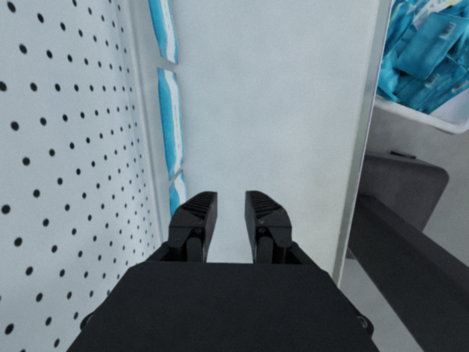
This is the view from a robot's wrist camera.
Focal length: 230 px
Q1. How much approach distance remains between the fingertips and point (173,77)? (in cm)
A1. Approx. 16.4 centimetres.

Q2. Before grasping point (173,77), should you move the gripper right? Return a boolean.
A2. False

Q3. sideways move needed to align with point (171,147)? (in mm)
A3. 77 millimetres left or so.

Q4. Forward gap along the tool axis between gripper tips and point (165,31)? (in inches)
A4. Around 4.6 inches forward.

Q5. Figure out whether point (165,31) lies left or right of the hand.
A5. Pretty sure it's left.

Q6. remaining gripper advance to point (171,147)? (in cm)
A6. 10.6 centimetres from the fingertips.

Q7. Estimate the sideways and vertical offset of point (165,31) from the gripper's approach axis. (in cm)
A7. It's 7.4 centimetres left and 15.4 centimetres up in the gripper's frame.

